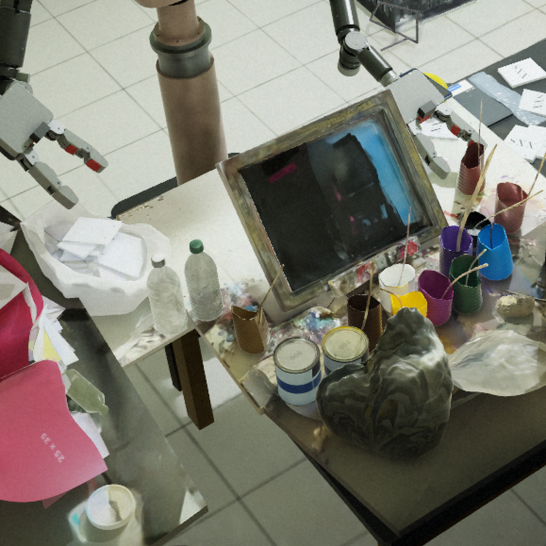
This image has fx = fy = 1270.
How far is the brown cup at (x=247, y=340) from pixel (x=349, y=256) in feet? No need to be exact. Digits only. 1
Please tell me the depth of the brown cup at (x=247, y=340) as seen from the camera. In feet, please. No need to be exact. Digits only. 9
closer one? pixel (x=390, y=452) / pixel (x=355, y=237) pixel (x=390, y=452)
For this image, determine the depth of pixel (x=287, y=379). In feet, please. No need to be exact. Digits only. 9
